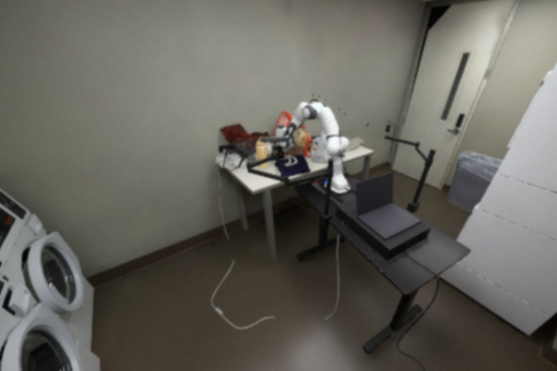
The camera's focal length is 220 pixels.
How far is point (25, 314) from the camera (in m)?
1.023
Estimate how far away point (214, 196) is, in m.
2.325
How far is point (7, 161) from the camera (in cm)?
134.8
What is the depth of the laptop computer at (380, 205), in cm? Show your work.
Actual span ≈ 37.3 cm
Edges: (366, 179), (397, 234)
Span in the image = sqrt((397 - 366)^2 + (234 - 179)^2) = 63 px
Depth = focal length * actual span / span in the image = 220 * 37.3 / 63 = 130.3 cm
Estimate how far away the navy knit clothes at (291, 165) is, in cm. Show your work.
Actual span ≈ 26.1 cm
Edges: (278, 168), (306, 162)
Span in the image = sqrt((306 - 278)^2 + (168 - 162)^2) = 29 px
Depth = focal length * actual span / span in the image = 220 * 26.1 / 29 = 198.0 cm
